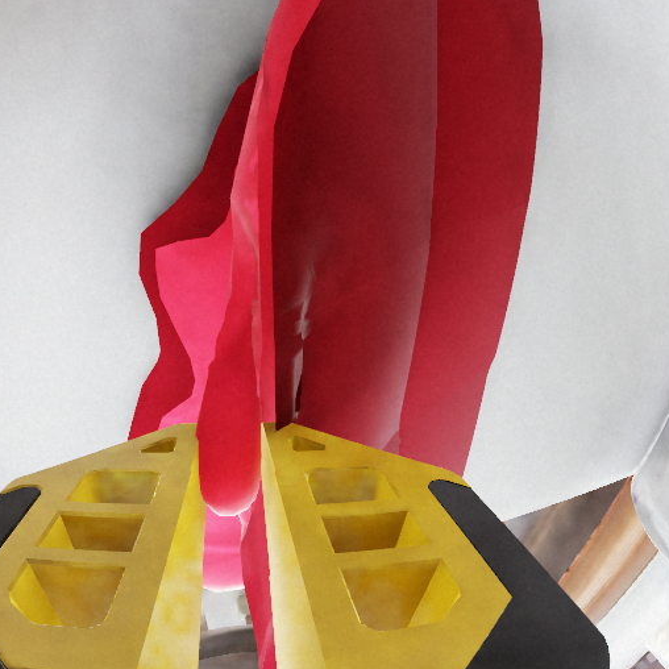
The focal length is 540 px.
> How much further away from here is point (635, 609) than point (601, 462)?
Looks like 46 centimeters.
> Along the viewing direction, how far away is point (262, 565)?
The depth is 14 centimeters.
> Distance of point (586, 121) from the lens?
I'd estimate 19 centimeters.
> If you measured straight from point (586, 121) to point (601, 462) with a ruler, what would you get?
About 24 centimeters.
> Point (269, 310) — depth?
Maybe 11 centimeters.
